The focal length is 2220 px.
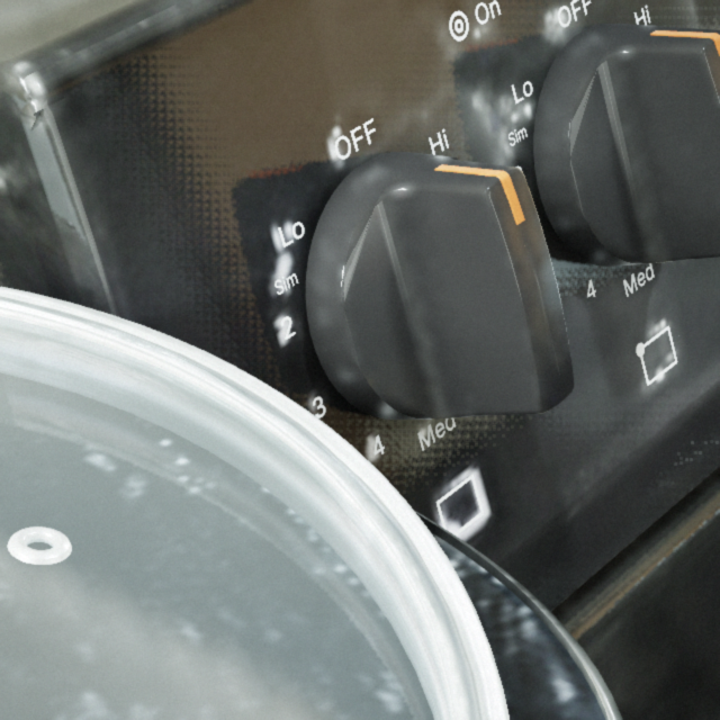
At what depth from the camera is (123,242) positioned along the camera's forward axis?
39.5 centimetres

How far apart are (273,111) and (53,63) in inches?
2.03

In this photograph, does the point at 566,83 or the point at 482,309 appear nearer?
the point at 482,309

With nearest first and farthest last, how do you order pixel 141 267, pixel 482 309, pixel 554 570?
pixel 141 267 → pixel 482 309 → pixel 554 570

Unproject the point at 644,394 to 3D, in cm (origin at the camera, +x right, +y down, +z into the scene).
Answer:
(6.5, 0.8, 51.1)

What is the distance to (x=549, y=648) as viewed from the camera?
0.31 m

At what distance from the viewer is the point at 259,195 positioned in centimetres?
41.9

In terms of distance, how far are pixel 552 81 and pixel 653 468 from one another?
0.337 ft

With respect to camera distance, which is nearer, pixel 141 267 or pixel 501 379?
pixel 141 267

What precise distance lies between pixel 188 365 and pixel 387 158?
98 millimetres

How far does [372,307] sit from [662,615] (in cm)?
19.3

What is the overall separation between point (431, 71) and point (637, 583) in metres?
0.18

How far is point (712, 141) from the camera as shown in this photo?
0.47 m

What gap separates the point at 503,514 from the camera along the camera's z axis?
0.48 meters

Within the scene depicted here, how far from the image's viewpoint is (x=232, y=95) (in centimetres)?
41.3

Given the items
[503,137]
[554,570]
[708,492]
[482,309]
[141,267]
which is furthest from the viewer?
[708,492]

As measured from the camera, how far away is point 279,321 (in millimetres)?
425

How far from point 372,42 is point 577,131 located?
0.183 feet

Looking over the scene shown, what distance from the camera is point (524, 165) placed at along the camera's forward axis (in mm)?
475

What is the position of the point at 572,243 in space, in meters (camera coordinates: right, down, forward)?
(0.046, -0.025, 0.485)

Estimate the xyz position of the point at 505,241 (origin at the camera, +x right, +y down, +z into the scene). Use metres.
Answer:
(0.027, -0.022, 0.416)

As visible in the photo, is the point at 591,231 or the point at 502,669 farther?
the point at 591,231

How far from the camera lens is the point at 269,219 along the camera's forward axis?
1.382 feet
